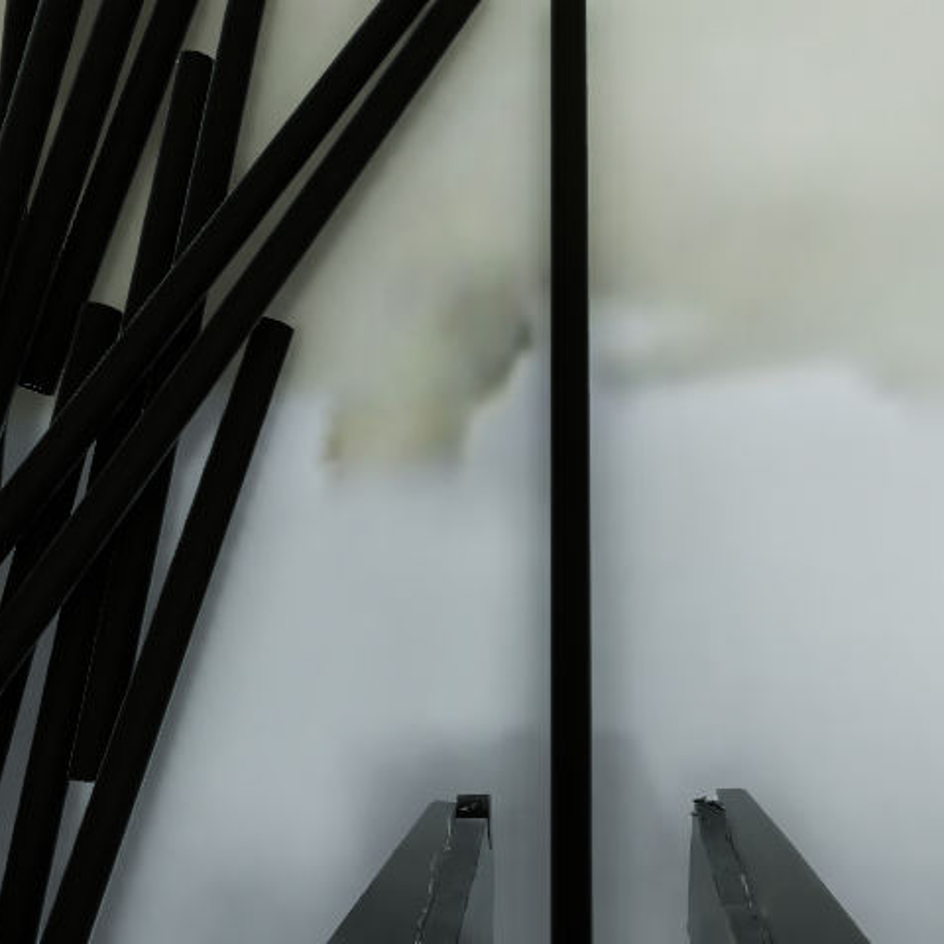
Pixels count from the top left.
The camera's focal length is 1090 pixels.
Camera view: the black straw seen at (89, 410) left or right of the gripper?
left
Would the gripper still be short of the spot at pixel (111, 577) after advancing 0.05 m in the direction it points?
no
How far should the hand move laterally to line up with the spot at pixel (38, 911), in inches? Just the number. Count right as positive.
-2.1
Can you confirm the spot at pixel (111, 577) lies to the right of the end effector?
no
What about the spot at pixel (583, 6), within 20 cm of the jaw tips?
yes
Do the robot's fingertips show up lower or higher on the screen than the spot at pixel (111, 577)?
lower
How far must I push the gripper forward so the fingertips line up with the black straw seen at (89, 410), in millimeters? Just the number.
31
